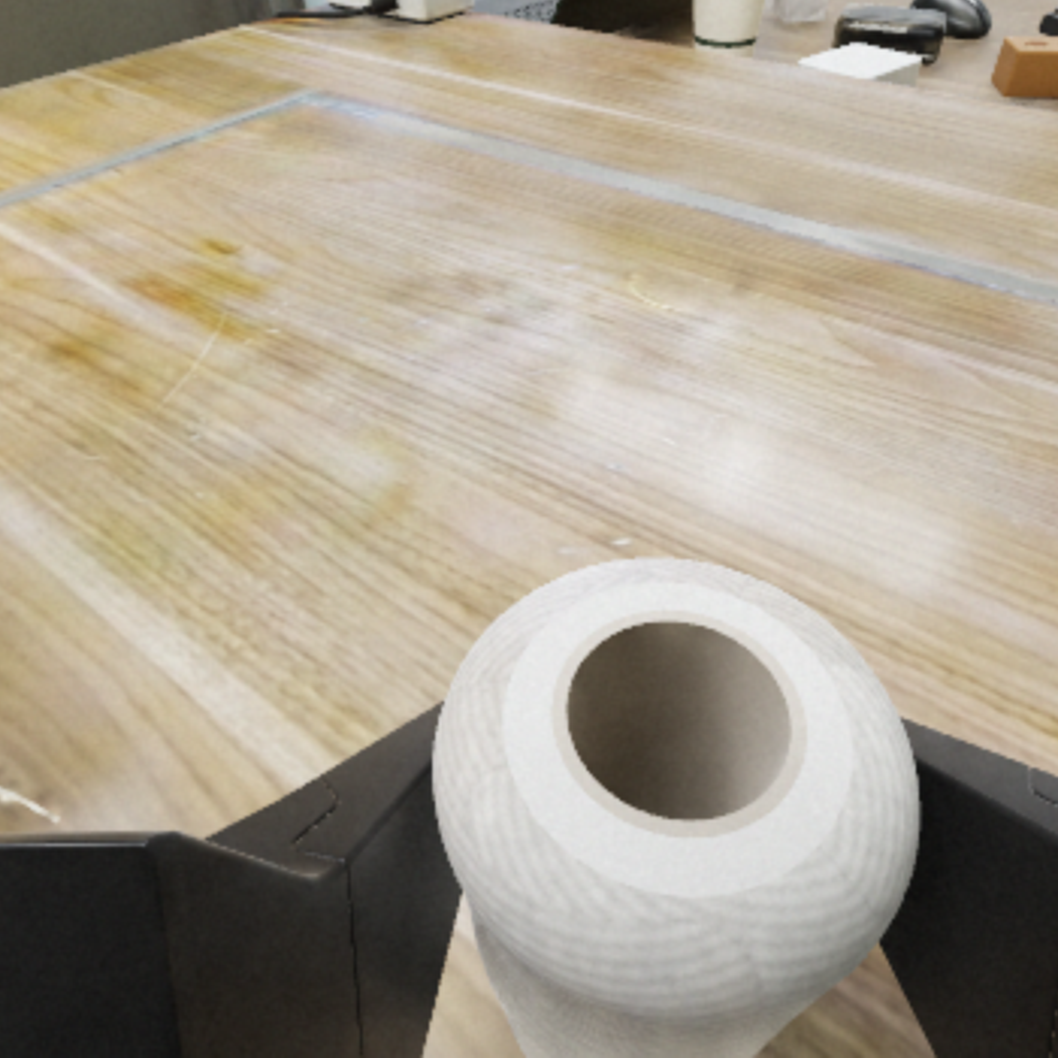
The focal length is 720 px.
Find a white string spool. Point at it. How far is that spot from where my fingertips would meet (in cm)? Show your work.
Where the fingertips would meet: pixel (624, 728), depth ~ 10.8 cm
White string spool: pixel (711, 856), depth ~ 6.1 cm
Ahead = object depth - fingertip depth = 6.1 - 10.8 = -4.7 cm
Right of the fingertips ~ 0.4 cm
Down from the fingertips ~ -0.3 cm
Distance = sqrt(ahead**2 + right**2 + down**2) = sqrt((-4.7)**2 + 0.4**2 + (-0.3)**2) = 4.7 cm
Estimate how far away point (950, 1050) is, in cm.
7.2
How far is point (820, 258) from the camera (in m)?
0.363
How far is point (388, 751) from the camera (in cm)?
8.0
